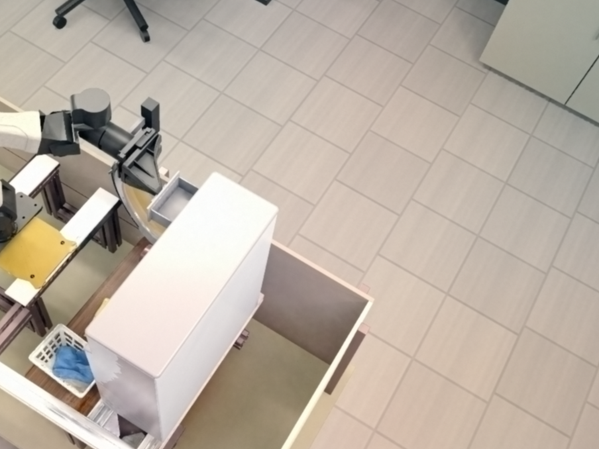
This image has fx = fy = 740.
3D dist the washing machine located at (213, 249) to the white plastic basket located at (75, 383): 0.56 m
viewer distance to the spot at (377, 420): 2.55 m
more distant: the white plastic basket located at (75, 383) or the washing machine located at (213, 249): The white plastic basket
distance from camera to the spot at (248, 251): 1.29 m
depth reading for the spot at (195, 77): 3.18 m
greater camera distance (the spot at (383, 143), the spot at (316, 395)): The spot at (383, 143)
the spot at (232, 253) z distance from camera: 1.28 m
